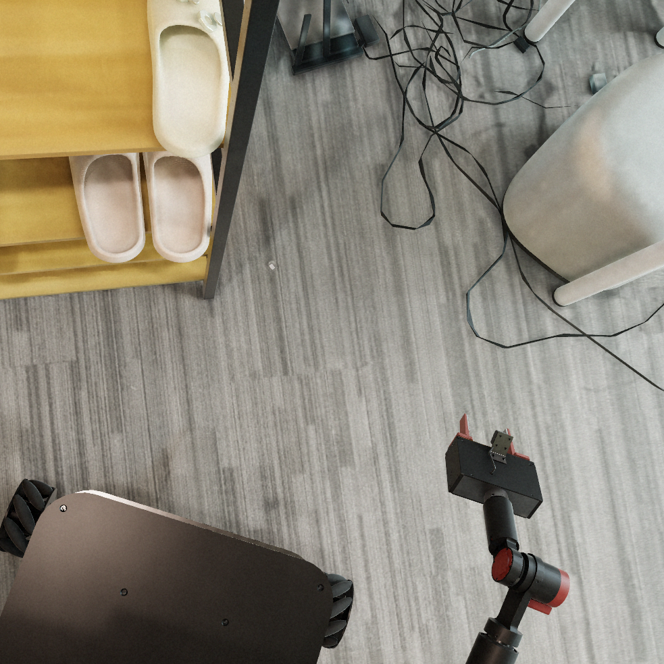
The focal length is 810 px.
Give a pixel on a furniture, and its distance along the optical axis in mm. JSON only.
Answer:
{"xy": [659, 250], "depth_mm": 1599}

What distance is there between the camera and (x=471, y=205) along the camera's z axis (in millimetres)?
2034

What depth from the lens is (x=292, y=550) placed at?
180.4 cm

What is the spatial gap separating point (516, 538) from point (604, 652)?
0.976 metres

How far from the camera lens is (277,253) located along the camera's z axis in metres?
1.910

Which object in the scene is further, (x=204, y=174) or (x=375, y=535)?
(x=375, y=535)

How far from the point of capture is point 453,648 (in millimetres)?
1841

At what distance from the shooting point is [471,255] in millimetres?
2011

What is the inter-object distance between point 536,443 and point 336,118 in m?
0.935

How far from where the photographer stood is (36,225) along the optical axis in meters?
1.332

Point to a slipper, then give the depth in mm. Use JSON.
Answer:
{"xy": [121, 227], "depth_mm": 1336}

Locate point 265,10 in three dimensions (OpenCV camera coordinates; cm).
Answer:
(-5.7, -27.4, 69.2)

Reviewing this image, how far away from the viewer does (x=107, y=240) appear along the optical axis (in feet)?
4.355

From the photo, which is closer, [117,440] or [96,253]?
[96,253]

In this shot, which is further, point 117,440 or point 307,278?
point 307,278

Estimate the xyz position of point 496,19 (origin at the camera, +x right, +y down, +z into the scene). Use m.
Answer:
(0.433, -0.825, 2.138)

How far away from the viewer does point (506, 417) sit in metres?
1.960

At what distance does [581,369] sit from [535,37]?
0.875 metres

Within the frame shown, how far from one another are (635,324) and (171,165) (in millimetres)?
1289
